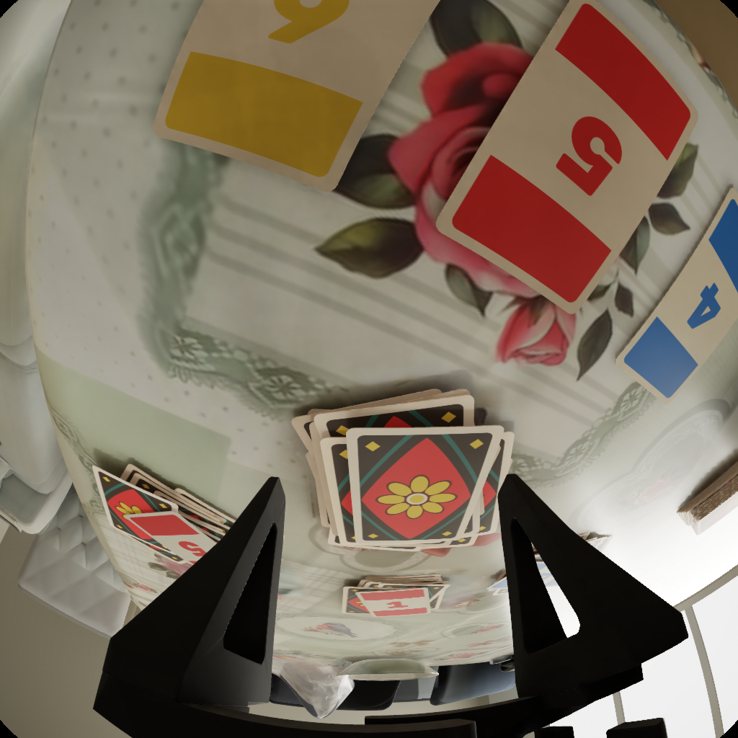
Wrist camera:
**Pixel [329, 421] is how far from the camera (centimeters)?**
11.7 centimeters

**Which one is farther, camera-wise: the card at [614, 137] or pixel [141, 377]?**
pixel [141, 377]

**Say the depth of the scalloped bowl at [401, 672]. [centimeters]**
47.5 centimeters

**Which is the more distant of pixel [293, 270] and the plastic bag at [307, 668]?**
the plastic bag at [307, 668]

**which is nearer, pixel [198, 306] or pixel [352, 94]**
pixel [352, 94]

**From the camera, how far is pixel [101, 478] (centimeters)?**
14.8 centimeters

